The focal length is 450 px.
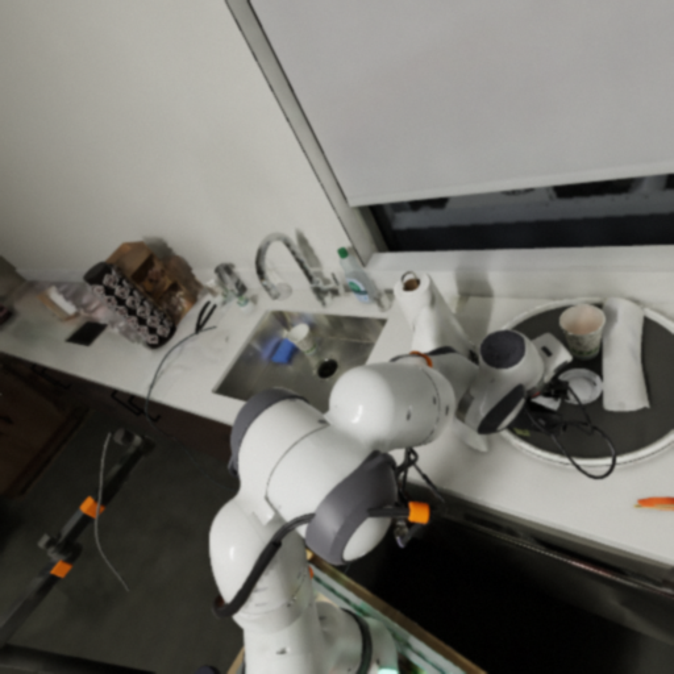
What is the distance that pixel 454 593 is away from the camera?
164.5 centimetres

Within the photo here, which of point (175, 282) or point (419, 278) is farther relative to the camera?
point (175, 282)

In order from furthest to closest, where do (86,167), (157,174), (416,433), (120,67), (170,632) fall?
(170,632) > (86,167) > (157,174) > (120,67) > (416,433)

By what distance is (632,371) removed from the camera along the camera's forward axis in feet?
3.077

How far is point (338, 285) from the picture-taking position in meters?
1.543

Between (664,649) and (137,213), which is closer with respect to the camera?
(664,649)

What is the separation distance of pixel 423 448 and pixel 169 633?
5.618 ft

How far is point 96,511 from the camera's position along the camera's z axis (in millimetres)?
927

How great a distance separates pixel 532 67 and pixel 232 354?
4.186 ft

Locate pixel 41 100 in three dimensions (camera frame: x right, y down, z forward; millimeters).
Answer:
(-1042, -833, 1579)

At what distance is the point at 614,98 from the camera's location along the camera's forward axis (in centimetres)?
85.6

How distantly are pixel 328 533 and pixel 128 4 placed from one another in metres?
1.319

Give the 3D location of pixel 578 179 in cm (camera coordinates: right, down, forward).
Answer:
(54.4, -35.4, 100.8)

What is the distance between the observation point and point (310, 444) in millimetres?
465

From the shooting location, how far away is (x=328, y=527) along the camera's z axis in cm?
41.8

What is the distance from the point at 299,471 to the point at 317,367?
1.247 metres

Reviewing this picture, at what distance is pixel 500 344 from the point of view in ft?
2.338
